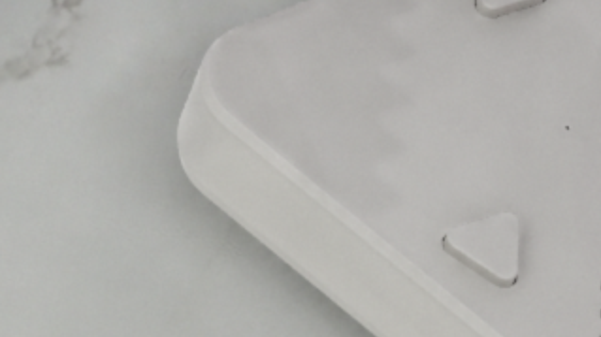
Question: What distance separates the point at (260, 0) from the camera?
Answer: About 89.0 centimeters

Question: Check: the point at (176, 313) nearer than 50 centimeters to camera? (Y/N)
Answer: N

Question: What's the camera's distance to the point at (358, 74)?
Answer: About 82.3 centimeters

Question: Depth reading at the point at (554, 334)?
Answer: About 80.0 centimeters

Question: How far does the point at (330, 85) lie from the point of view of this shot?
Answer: About 82.1 centimeters

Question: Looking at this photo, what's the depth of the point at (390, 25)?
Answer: About 83.1 centimeters

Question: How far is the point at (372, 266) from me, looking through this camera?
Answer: About 81.0 centimeters

